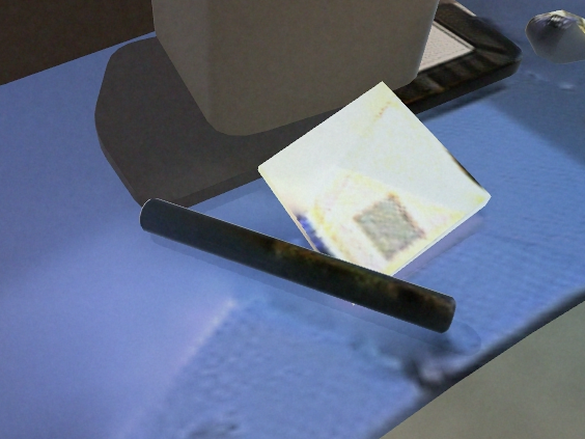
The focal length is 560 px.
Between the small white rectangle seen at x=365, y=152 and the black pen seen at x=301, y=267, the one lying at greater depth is the small white rectangle.
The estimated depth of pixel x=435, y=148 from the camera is 27 cm.
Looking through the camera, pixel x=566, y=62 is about 35 cm away.
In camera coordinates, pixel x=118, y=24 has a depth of 33 cm.
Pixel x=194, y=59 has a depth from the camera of 27 cm.
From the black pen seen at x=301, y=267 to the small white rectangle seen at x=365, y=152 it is 8 cm.
